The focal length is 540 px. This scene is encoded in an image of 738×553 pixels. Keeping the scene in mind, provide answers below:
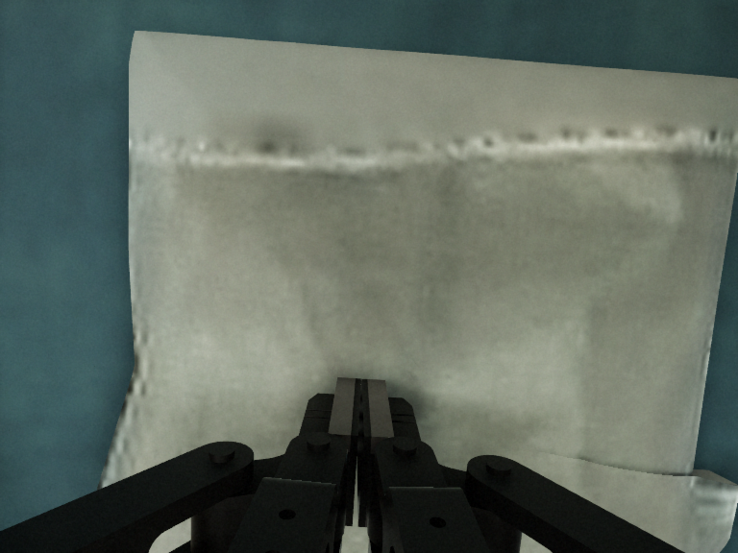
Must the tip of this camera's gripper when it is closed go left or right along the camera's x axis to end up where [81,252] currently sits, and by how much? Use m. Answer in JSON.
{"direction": "left", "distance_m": 0.084}

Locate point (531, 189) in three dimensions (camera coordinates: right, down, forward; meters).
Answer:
(0.045, -0.024, 0.149)

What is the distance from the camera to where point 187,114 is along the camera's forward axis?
149 millimetres

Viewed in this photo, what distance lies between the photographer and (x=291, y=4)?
0.151m

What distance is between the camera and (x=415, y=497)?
85 millimetres

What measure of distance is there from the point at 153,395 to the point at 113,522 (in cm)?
7.8

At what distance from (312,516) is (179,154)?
11.0cm

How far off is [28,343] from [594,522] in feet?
0.539

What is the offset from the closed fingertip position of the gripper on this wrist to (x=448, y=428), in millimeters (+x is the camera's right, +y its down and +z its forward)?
(25, 3, 5)

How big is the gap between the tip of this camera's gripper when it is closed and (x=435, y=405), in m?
0.022

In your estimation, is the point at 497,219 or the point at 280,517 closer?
the point at 280,517

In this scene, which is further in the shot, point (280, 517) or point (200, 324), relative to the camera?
point (200, 324)

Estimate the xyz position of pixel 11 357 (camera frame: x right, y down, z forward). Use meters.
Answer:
(-0.112, 0.025, 0.168)

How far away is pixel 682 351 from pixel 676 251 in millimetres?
32

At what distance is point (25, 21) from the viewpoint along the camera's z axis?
151 millimetres

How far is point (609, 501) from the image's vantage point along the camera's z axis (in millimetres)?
161

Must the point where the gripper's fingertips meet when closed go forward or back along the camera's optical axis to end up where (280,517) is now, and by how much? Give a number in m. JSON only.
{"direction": "back", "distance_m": 0.070}

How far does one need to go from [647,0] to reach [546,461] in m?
0.135

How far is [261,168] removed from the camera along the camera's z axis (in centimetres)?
14.7

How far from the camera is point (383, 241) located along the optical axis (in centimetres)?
14.8

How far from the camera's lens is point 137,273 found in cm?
15.7

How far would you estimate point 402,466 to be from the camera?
0.104m

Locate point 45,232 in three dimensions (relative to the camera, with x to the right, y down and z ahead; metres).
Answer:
(-0.097, -0.013, 0.161)

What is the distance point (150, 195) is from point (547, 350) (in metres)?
0.121
